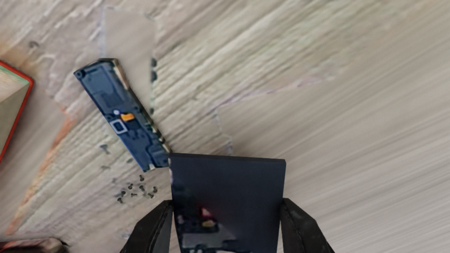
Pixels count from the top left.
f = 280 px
Does the dark phone module at (x=153, y=147) appear on the right-hand side relative to the gripper?
no
how far do the fingers have to go forward to get to the dark phone module at (x=153, y=147)
Use millimeters.
Along where the gripper points, the separation between its tips and the dark phone module at (x=153, y=147) is 40 mm.
